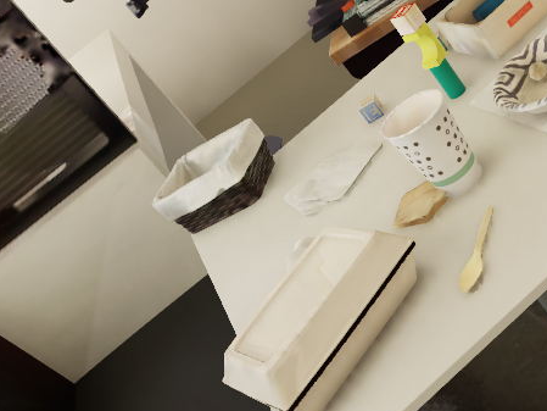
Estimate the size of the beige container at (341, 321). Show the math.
Real span ≈ 21.4 cm
Edge pixels: (259, 401), (382, 231)
Span in pixels = √((382 − 259)² + (401 − 231)²) = 210 px
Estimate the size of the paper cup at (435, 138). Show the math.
Real span ≈ 13.3 cm
Edge pixels: (400, 103), (477, 180)
Span in pixels = √((477 − 400)² + (180 − 103)²) = 109 px
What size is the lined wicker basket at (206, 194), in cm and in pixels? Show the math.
Real span ≈ 21.2 cm
Edge pixels: (159, 212), (270, 150)
Span in pixels = √((270 − 159)² + (212 − 150)²) = 127 px
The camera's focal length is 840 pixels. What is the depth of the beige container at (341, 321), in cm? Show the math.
Distance = focal length × real span / span in pixels = 840 × 21.4 / 210 = 85.6 cm
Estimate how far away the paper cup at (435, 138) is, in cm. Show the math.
Distance = focal length × real span / span in pixels = 840 × 13.3 / 109 = 102.5 cm
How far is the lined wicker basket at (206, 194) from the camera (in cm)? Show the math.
Distance = focal length × real span / span in pixels = 840 × 21.2 / 127 = 140.2 cm
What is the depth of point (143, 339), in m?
1.84
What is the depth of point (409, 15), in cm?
118.4
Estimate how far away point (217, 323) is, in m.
1.69
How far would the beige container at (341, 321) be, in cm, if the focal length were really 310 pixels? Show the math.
Distance = focal length × real span / span in pixels = 310 × 21.4 / 210 = 31.6 cm
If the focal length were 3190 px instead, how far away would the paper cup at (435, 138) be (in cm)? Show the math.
Distance = focal length × real span / span in pixels = 3190 × 13.3 / 109 = 389.2 cm
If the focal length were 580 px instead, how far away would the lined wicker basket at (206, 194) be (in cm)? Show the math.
Distance = focal length × real span / span in pixels = 580 × 21.2 / 127 = 96.8 cm
